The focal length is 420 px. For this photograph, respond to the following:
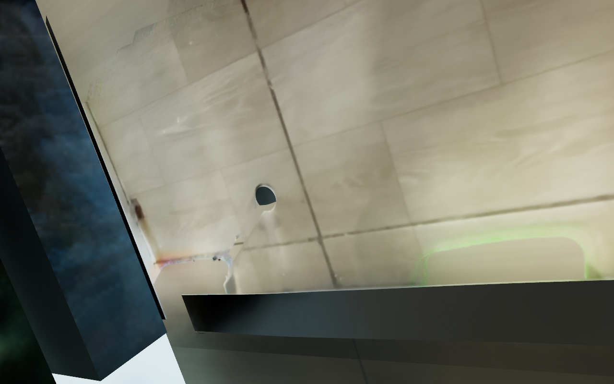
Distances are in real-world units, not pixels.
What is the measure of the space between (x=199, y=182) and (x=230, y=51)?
0.21 meters

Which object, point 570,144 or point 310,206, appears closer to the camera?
point 570,144

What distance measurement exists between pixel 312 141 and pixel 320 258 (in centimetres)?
16.8

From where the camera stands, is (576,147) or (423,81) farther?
(423,81)

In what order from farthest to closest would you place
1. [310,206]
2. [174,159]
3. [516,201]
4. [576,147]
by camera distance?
[174,159]
[310,206]
[516,201]
[576,147]

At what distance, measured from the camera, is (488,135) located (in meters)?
0.44

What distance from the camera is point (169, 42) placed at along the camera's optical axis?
625 millimetres

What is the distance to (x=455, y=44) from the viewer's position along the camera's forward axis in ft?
1.41

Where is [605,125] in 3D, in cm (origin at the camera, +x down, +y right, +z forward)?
(-6.1, 27.2, 38.7)

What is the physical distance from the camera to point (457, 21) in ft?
1.39

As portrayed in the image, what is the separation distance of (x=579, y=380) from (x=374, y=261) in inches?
10.13

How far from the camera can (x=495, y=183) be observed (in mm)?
451

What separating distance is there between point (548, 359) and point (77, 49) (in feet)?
2.75

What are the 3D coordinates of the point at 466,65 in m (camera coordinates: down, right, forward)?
(-0.129, 0.162, 0.431)

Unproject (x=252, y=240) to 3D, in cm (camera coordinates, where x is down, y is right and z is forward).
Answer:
(7.6, -8.4, 65.9)

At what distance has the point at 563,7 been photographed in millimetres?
377

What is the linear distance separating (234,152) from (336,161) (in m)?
0.17

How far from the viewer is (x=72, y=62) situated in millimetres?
753

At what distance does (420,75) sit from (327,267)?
0.29m

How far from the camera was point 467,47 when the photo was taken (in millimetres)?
426

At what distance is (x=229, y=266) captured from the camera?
70.3 cm

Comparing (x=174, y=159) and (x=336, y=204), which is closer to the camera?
(x=336, y=204)

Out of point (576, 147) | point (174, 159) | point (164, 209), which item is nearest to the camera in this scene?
point (576, 147)
